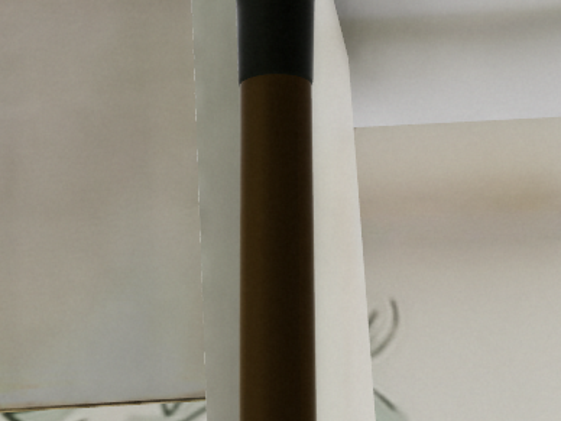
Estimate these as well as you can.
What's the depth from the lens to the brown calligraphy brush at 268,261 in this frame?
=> The estimated depth of the brown calligraphy brush at 268,261 from the camera is 92 millimeters.
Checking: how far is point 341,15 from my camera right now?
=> The camera is separated from point 341,15 by 382 millimeters.
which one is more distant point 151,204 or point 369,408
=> Of the two, point 151,204 and point 369,408, the farther is point 369,408.
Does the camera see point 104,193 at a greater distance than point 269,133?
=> Yes.
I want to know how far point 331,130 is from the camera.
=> The z-distance from the camera to point 331,130 is 308 millimeters.
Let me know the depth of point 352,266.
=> Point 352,266 has a depth from the camera of 339 millimeters.
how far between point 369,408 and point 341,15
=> The Euclidean distance from point 369,408 to point 341,15 measures 152 millimeters.
